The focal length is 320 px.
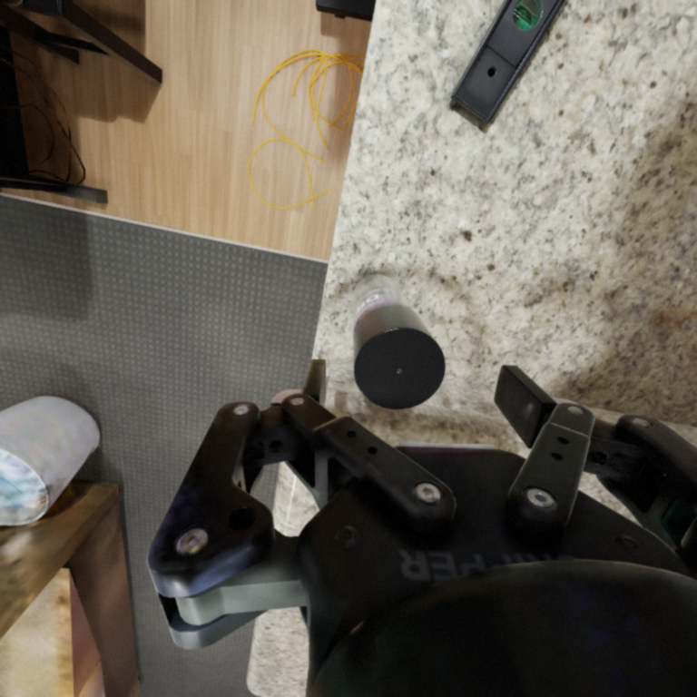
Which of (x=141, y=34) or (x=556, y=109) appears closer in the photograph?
(x=556, y=109)

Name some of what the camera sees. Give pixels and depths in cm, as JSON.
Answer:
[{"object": "piano bench", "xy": [57, 43], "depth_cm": 82.7}, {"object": "bottle", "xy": [382, 288], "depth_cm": 26.2}]

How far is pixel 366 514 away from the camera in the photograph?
75mm

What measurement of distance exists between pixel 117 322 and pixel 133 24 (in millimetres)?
938

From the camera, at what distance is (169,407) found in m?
1.398

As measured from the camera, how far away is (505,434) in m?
0.271

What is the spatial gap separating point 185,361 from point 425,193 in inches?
50.07

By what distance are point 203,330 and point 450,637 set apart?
1.361m

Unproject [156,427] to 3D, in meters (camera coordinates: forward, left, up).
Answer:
(1.437, 0.868, -0.355)

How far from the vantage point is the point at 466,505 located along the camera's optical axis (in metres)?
0.077

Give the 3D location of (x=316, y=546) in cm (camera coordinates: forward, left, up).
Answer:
(6.7, 0.7, -4.2)

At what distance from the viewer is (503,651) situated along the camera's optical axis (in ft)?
0.107

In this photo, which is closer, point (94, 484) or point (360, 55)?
point (360, 55)

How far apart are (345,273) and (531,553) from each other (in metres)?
0.292

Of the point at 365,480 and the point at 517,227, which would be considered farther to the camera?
the point at 517,227

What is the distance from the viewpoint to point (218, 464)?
85 mm

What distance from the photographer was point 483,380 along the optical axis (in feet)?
1.234

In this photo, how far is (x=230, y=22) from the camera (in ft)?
2.967
